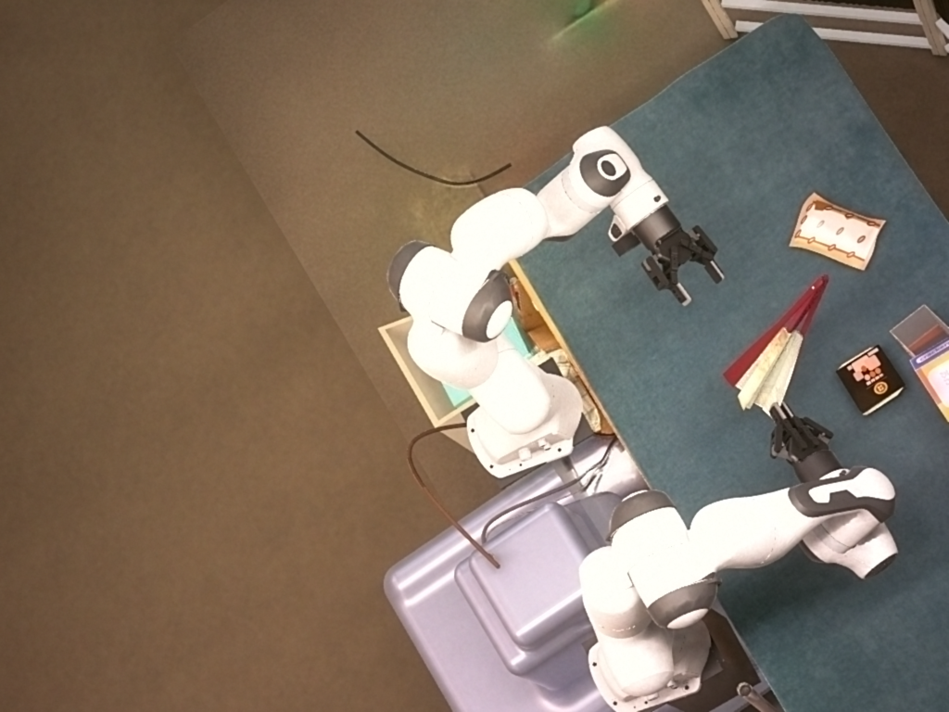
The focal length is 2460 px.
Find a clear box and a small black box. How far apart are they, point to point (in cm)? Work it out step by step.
Clear box: pixel (913, 333), depth ≈ 426.5 cm
Small black box: pixel (864, 384), depth ≈ 436.5 cm
Offset in the image plane ≈ 11.3 cm
Depth offset = 436.5 − 426.5 = 10.0 cm
Distance = √(offset in the image plane² + depth offset²) = √(11.3² + 10.0²) = 15.1 cm
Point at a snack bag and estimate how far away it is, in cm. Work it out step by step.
Location: (845, 238)
Edges: (799, 218), (873, 248)
Apparent size = √((873 − 799)² + (248 − 218)²) = 80 px
Physical size ≈ 14.9 cm
Depth = focal length × physical size / apparent size = 2460 × 14.9 / 80 = 458.2 cm
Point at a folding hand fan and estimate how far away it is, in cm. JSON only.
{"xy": [756, 381], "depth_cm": 420.1}
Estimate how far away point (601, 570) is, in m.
3.809
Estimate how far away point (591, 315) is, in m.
4.585
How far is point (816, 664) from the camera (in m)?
4.304
